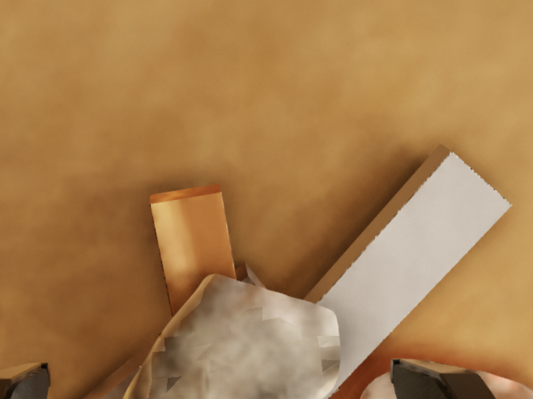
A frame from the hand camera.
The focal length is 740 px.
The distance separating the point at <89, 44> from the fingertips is 81 millimeters.
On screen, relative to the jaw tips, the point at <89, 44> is higher.
